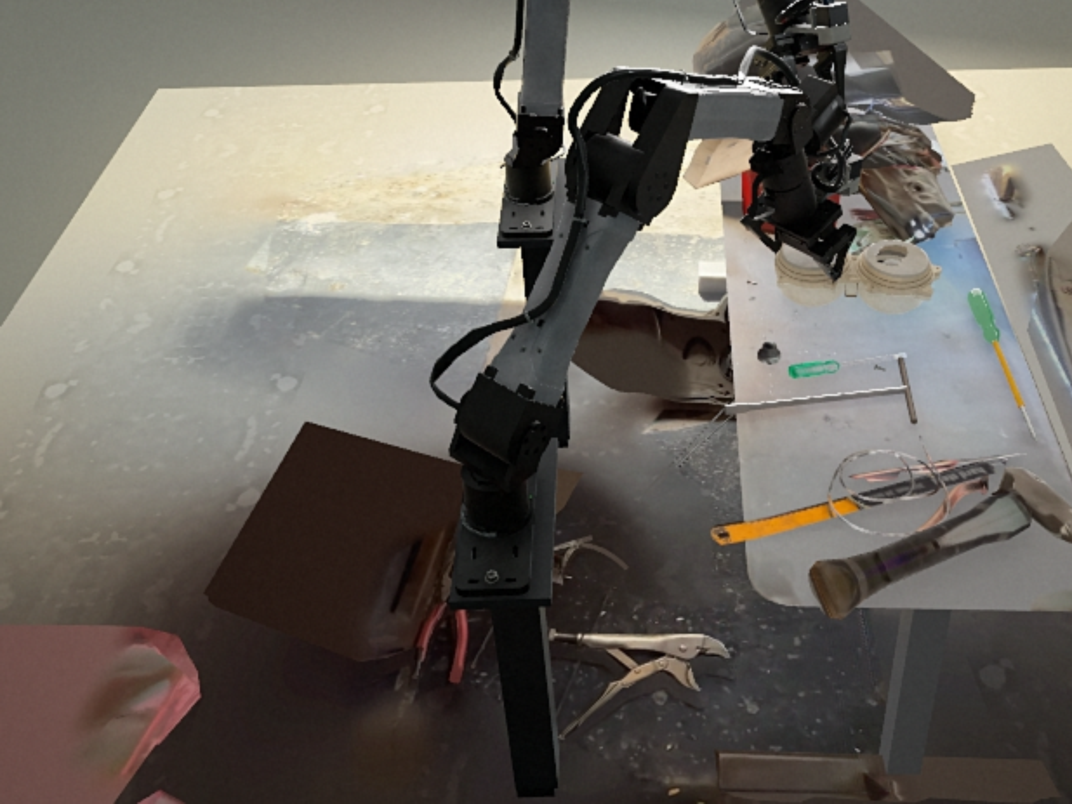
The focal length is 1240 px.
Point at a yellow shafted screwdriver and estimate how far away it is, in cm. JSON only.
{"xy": [979, 308], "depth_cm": 152.1}
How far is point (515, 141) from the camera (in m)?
1.707
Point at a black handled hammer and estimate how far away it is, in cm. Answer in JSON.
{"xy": [996, 523], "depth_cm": 120.7}
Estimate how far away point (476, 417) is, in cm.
116.4
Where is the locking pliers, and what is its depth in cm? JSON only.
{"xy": [631, 650], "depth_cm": 163.7}
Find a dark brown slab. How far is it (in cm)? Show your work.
Pixel: (377, 560)
Endpoints: (254, 508), (439, 573)
Span in the image = √((439 − 254)² + (573 − 508)²) = 196 px
Physical span ≈ 27.5 cm
Depth = focal length × physical span ÷ span in the image = 1240 × 27.5 ÷ 196 = 174.0 cm
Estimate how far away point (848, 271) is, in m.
1.534
